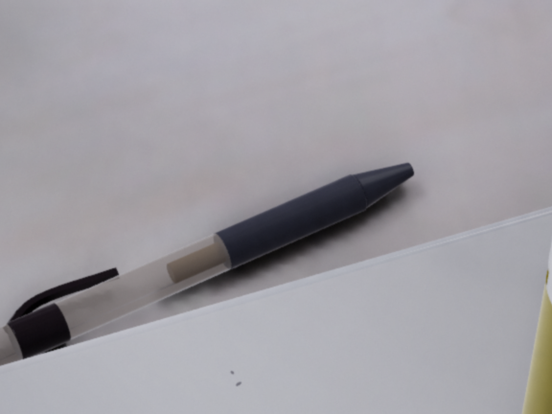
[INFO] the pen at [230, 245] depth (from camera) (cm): 71
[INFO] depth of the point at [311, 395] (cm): 63
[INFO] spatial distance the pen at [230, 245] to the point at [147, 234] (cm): 3
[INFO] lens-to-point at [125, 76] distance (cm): 75
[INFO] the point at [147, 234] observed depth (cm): 72
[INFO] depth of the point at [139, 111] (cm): 74
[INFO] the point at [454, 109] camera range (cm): 75
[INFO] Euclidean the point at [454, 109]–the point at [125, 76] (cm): 10
